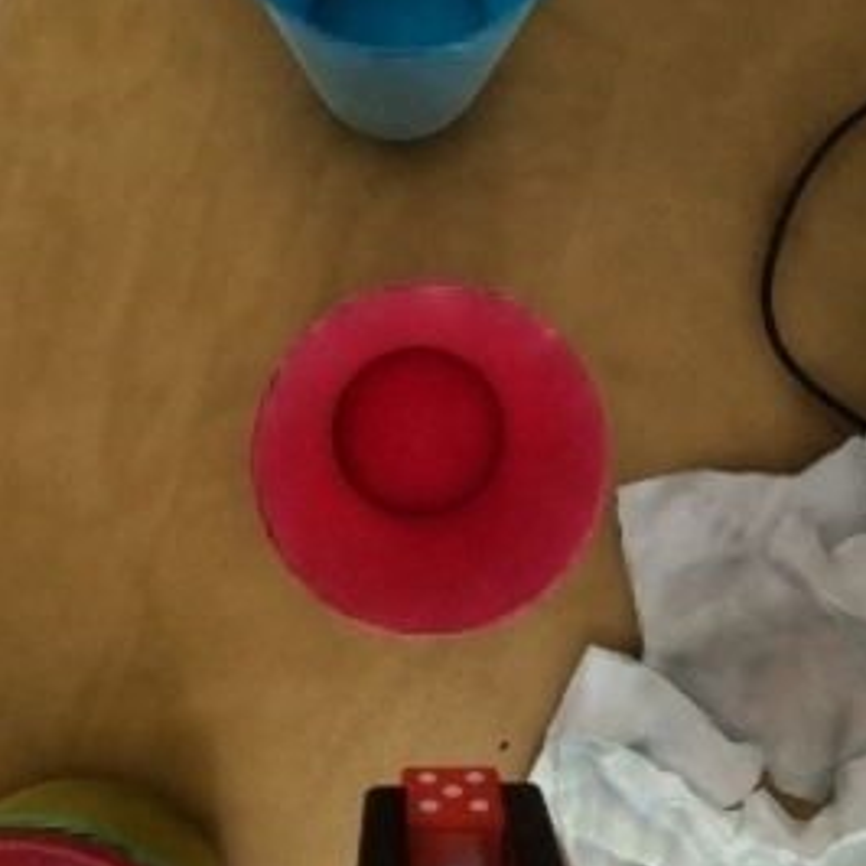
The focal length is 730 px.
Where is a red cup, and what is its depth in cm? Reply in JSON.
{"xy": [454, 463], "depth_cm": 23.6}
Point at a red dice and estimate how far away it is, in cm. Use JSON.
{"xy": [454, 838], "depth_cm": 9.7}
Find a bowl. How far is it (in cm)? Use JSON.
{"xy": [177, 857], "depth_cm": 21.9}
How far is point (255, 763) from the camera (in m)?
0.247
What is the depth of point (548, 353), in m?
0.162
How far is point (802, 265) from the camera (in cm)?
23.2
